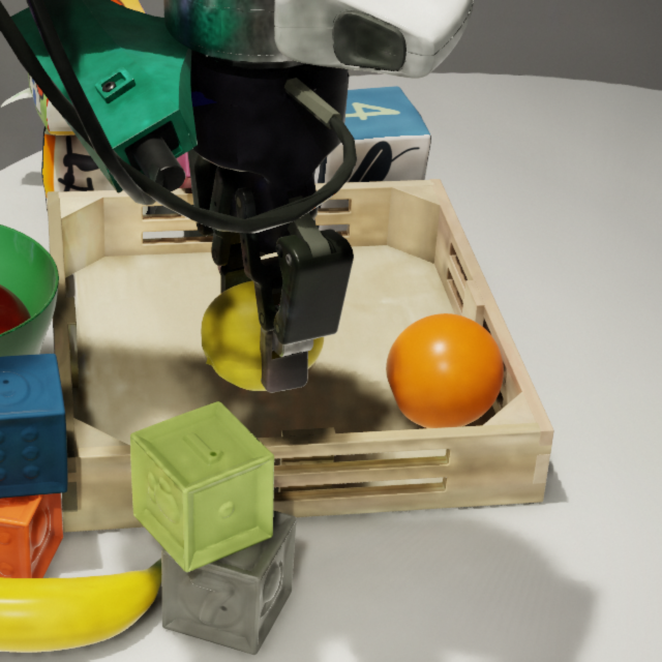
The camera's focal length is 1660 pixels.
The camera's distance to the grey block at pixel x=196, y=606 comes out to 86.2 centimetres.
From where the picture was taken, the yellow banana at pixel x=65, y=601 is about 84.2 centimetres away.
From where the picture was taken, the yellow-green block at pixel x=214, y=475 is about 81.5 centimetres away.
The distance separating the yellow lemon at pixel x=235, y=351 and the orange at pixel x=437, y=390 is roughly 21.8 centimetres.
Comparing the yellow lemon at pixel x=235, y=351 and the orange at pixel x=437, y=390, the smaller distance from the camera belongs to the yellow lemon.
The camera is separated from the spot at x=377, y=403 by 104.4 centimetres.
The distance from the camera to the spot at x=230, y=164 is 72.5 centimetres.
Of the spot at x=231, y=423 and the spot at x=111, y=66, the one in front from the camera's view is the spot at x=111, y=66.
